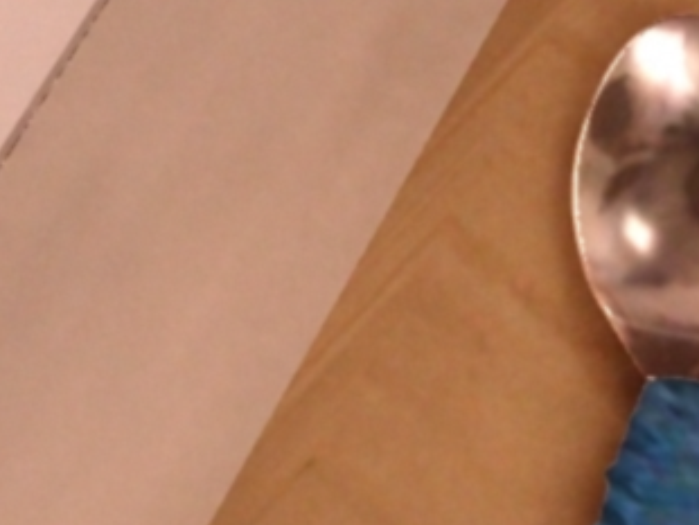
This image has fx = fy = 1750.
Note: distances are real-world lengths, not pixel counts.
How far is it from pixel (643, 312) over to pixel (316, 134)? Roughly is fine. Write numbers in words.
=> Five centimetres
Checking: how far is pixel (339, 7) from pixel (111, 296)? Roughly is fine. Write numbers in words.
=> Five centimetres
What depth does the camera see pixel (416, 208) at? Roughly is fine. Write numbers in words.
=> Twenty-five centimetres
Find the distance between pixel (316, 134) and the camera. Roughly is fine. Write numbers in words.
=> Twenty-one centimetres
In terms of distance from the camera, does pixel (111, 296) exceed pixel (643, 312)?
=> No
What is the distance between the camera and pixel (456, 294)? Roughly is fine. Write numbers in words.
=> Twenty-five centimetres
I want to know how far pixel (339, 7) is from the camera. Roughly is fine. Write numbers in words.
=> Twenty centimetres
